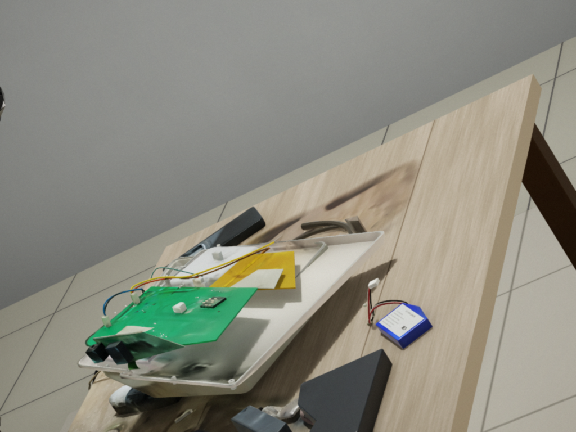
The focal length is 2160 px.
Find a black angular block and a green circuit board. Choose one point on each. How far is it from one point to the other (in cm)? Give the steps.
Black angular block: at (327, 397), depth ~ 206.8 cm
Green circuit board: at (201, 315), depth ~ 220.9 cm
Difference in the image plane ~ 14.6 cm
Depth difference = 220.9 - 206.8 = 14.1 cm
Distance = sqrt(difference in the image plane**2 + depth difference**2) = sqrt(14.6**2 + 14.1**2) = 20.3 cm
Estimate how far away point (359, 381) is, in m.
2.060
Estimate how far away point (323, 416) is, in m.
2.037
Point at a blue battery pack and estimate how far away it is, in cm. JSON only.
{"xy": [395, 324], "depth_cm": 214.9}
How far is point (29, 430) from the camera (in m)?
4.049
